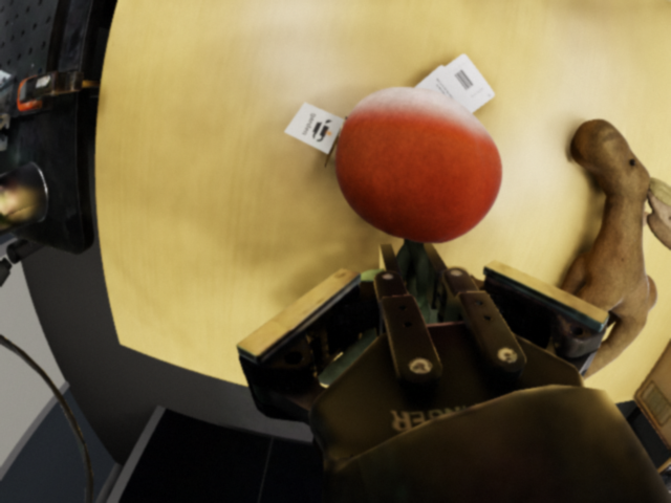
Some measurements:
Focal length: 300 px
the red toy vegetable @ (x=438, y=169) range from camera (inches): 4.1
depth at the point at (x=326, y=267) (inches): 8.4
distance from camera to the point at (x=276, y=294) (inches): 8.9
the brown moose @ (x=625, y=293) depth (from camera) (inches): 5.7
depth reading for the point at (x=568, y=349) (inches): 3.0
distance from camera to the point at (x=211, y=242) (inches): 8.3
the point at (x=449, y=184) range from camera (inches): 4.1
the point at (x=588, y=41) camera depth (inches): 5.1
